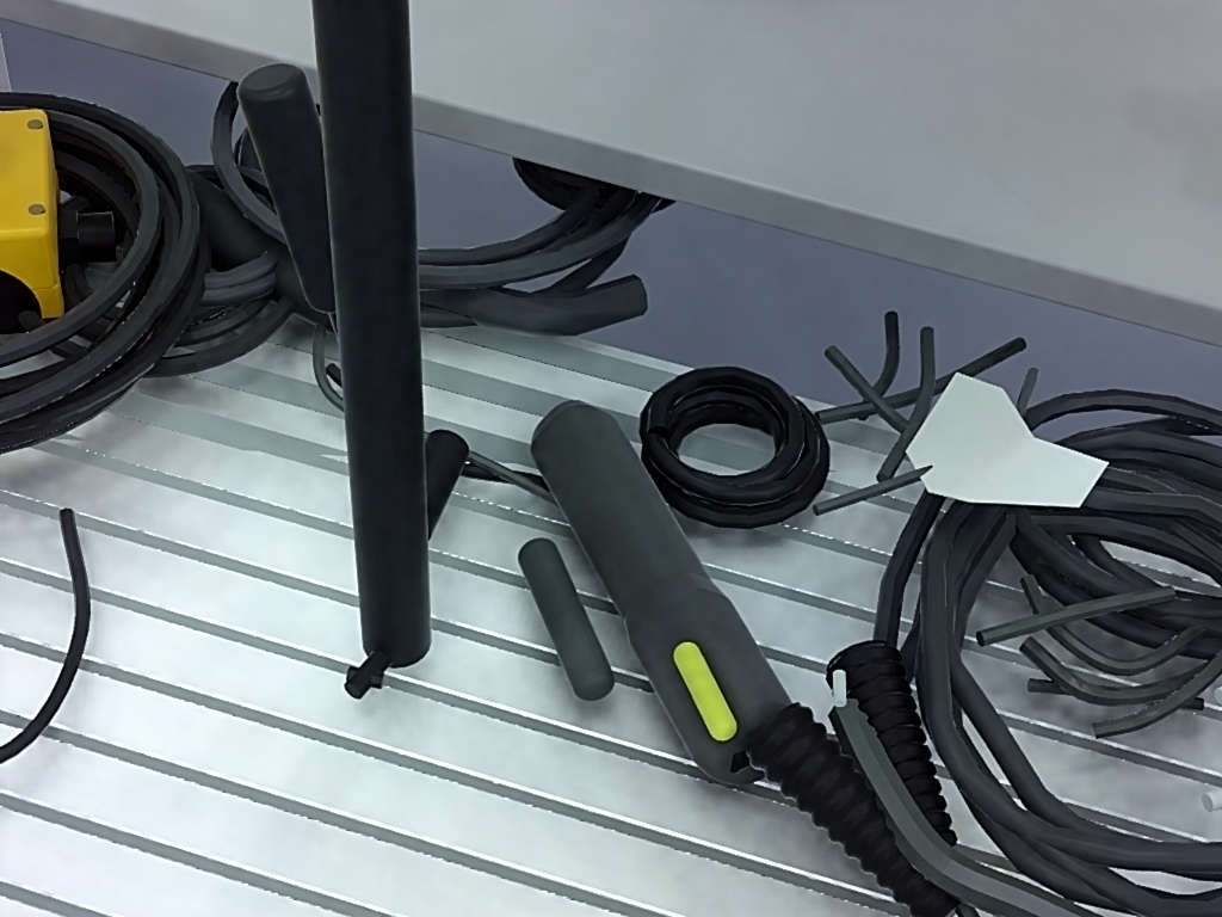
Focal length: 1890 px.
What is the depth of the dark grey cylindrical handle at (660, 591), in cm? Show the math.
Actual size ≈ 3.6 cm
Endpoints: (620, 615), (703, 566)
Size in pixels = √((703 − 620)² + (615 − 566)²) = 96 px
Depth = focal length × actual size ÷ size in pixels = 1890 × 3.6 ÷ 96 = 70.9 cm
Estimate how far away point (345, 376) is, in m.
0.571
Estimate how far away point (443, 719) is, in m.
0.668
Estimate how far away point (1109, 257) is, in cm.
73.2
